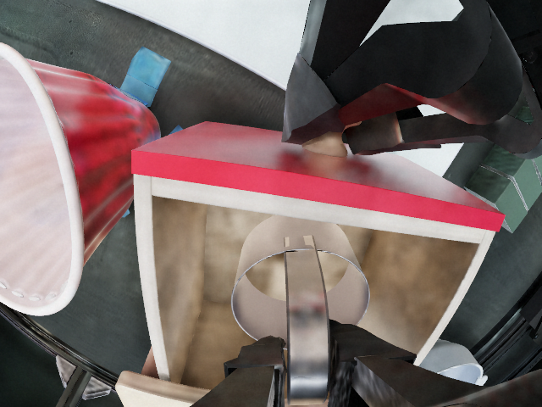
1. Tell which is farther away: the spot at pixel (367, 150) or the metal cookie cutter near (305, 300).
The spot at pixel (367, 150)
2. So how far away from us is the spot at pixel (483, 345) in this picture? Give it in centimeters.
Around 24 centimeters
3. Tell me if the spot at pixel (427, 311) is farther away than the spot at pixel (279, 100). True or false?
False
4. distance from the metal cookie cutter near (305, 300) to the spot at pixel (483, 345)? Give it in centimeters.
Around 34 centimeters
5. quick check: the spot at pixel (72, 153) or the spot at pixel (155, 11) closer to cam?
The spot at pixel (72, 153)
